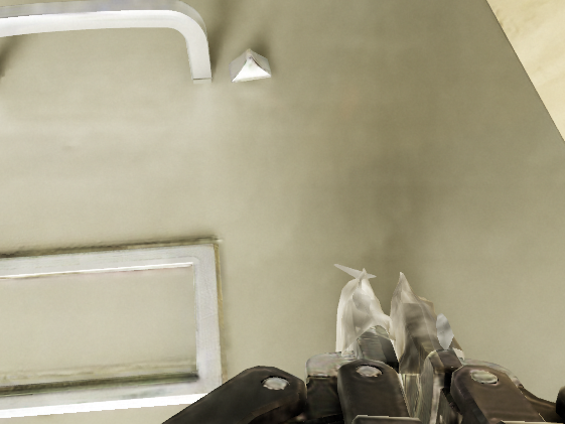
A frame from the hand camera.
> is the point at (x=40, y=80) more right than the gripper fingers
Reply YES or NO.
NO
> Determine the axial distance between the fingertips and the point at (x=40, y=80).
~11.0 cm
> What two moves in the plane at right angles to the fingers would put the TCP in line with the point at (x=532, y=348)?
4.7 cm to the right, 1.2 cm down
